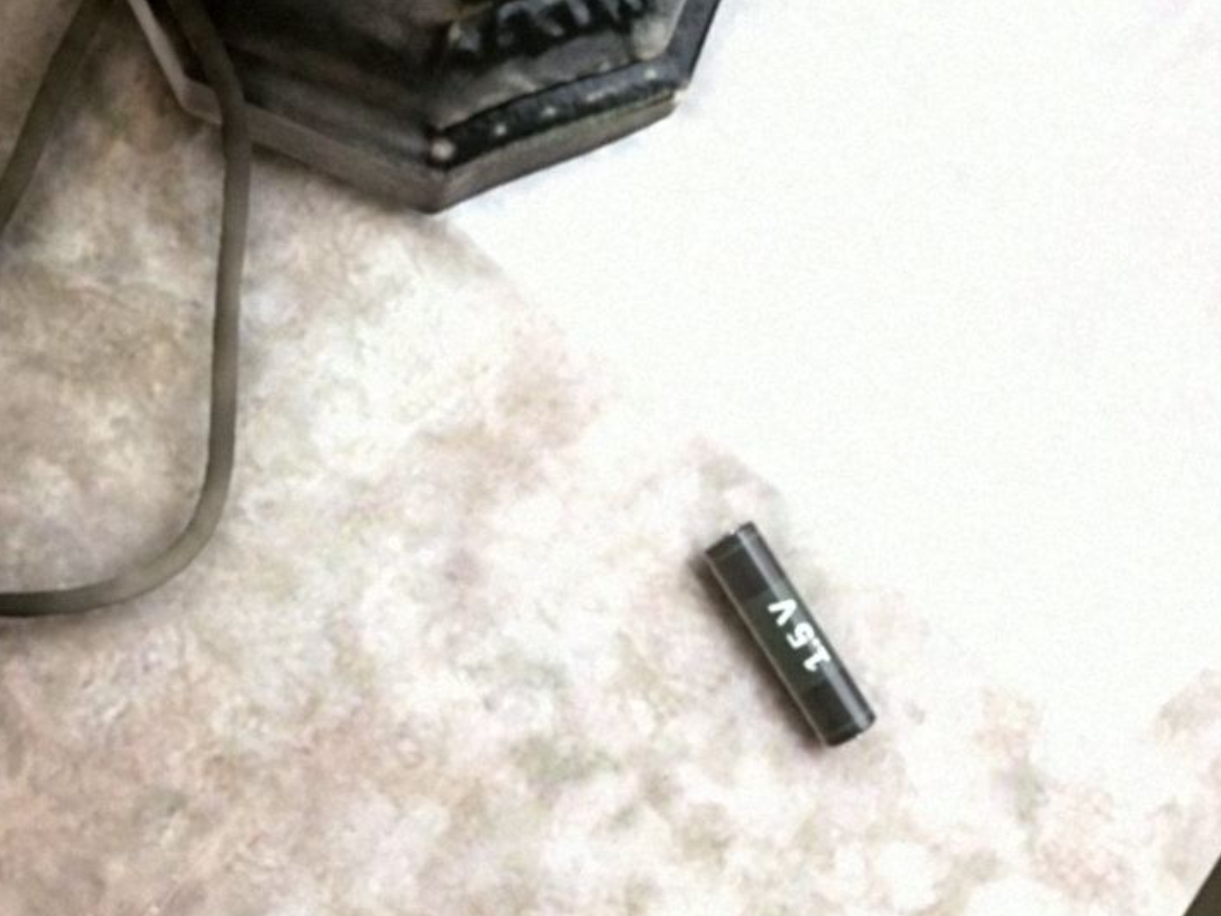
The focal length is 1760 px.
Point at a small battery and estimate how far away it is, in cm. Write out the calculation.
Pixel: (753, 597)
Endpoints: (725, 532), (856, 738)
Size in pixels = √((856 - 725)² + (738 - 532)²) = 244 px
Actual size ≈ 5.0 cm
Depth = focal length × actual size / size in pixels = 1760 × 5.0 / 244 = 36.1 cm
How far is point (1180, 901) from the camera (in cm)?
38.6
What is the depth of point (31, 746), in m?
0.338
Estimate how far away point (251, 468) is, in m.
0.350
